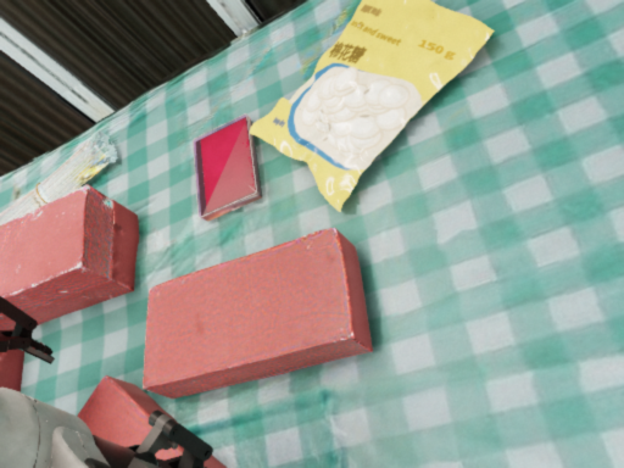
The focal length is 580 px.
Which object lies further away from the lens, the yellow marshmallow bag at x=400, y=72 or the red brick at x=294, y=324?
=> The yellow marshmallow bag.
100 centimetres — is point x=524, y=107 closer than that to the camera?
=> Yes.
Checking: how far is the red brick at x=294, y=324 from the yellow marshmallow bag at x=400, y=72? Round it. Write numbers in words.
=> Twenty-nine centimetres.
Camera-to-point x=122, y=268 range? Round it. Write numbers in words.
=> Seventy centimetres.
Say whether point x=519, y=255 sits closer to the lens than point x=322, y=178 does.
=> Yes.
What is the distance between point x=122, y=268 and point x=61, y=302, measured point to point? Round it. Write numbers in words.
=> Nine centimetres.
